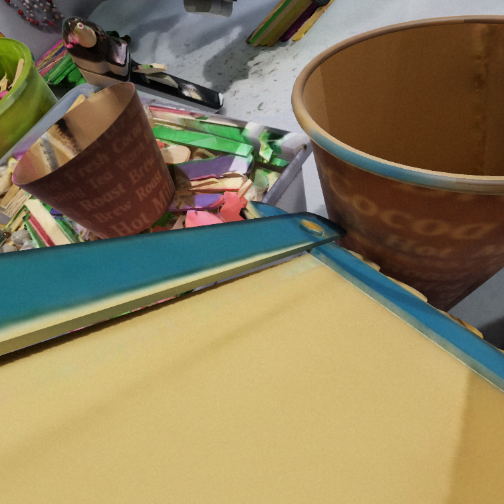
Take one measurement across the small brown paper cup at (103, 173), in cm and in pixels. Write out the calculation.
Real size ~ 7.9 cm
Endpoints: (61, 117), (144, 228)
Size in the image = sqrt((144 - 61)**2 + (228 - 117)**2) = 139 px
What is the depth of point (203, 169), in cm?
17.8
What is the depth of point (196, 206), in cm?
16.2
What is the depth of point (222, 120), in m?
0.179
